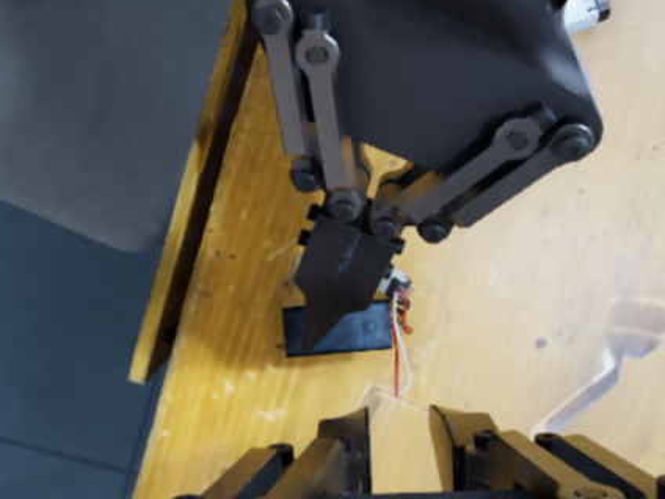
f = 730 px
Farther one, pixel (30, 83) or pixel (328, 278)? -> Pixel (30, 83)
From this vantage point, how far off is pixel (24, 112) in metres? -> 0.885 m
how far is pixel (30, 83) from pixel (355, 466) in real life
Use metres. -> 0.839 m
Work out how far pixel (328, 278) is from pixel (645, 193). Use metres. -> 0.144 m
What's the distance from my viewpoint to pixel (355, 466) in metres? -> 0.159 m
Which of pixel (276, 22) or pixel (157, 413) is the shorter distance from the camera? -> Pixel (276, 22)
